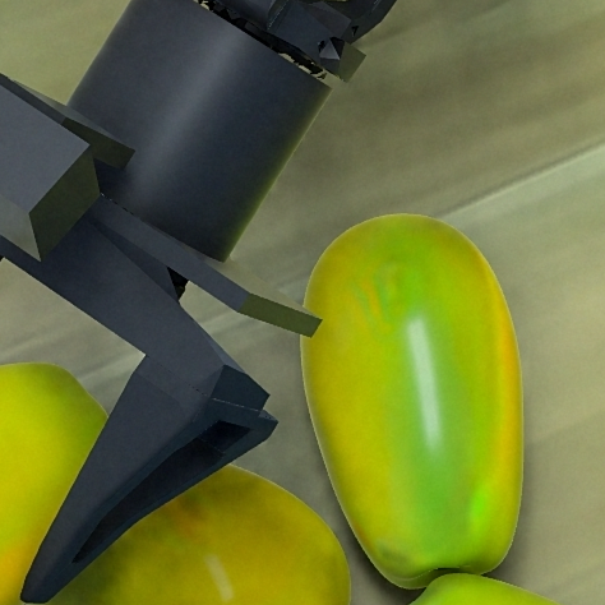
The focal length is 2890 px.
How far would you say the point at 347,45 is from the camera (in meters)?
0.737

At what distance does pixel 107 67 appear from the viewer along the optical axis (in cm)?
73.9

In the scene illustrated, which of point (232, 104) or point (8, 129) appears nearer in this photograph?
point (8, 129)

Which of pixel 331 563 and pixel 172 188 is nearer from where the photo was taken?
pixel 172 188

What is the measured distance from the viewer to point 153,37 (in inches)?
28.81

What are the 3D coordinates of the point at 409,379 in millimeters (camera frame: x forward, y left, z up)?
(842, -31, -22)

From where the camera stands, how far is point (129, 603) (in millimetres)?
826

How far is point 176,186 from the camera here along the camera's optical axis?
2.394ft

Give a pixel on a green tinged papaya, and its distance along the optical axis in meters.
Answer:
(407, 432), 0.840 meters

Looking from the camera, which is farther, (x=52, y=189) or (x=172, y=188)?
(x=172, y=188)

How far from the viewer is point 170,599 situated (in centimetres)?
82.1

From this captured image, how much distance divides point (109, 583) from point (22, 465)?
0.310 ft

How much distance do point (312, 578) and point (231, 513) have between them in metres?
0.030

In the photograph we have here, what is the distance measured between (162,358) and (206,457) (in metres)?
0.056

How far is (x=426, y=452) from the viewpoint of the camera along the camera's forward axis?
0.838m

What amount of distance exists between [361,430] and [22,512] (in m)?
0.139

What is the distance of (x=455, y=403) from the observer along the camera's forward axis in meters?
0.842

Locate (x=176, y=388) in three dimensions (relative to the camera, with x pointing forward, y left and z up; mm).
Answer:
(714, 31, -21)
